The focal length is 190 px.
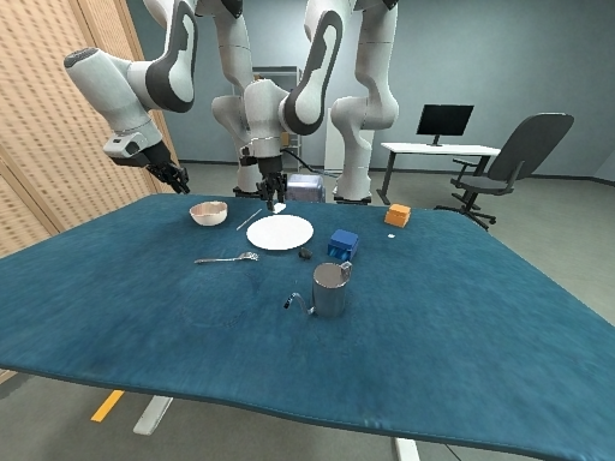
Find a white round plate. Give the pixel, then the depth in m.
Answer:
[281, 229], 0.632 m

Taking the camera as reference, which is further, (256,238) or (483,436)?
(256,238)

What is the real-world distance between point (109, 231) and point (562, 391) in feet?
3.578

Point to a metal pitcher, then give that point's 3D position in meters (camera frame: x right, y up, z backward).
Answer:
(334, 292), at (0.047, -0.108, -0.325)

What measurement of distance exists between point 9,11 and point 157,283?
1211 mm

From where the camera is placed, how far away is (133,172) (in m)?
1.130

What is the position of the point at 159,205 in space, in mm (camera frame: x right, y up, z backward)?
(-620, 103, -782)

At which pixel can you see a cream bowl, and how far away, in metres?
(207,210), 0.692 metres

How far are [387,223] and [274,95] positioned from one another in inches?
21.17

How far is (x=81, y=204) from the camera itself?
3.088 ft

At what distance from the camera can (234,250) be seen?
0.535m

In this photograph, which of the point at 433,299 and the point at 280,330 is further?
the point at 433,299

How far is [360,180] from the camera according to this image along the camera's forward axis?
81.8 cm

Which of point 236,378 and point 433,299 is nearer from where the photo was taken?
point 236,378

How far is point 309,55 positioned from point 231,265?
20.65 inches

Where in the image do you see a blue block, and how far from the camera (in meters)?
(340,246), 0.491 meters

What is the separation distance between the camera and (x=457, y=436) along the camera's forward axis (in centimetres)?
23.0

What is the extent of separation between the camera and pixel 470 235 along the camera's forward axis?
24.57 inches

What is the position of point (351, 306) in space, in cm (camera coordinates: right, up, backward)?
(9.0, -15.6, -38.3)

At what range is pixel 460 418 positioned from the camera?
0.796 ft

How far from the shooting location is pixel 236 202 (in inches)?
32.64
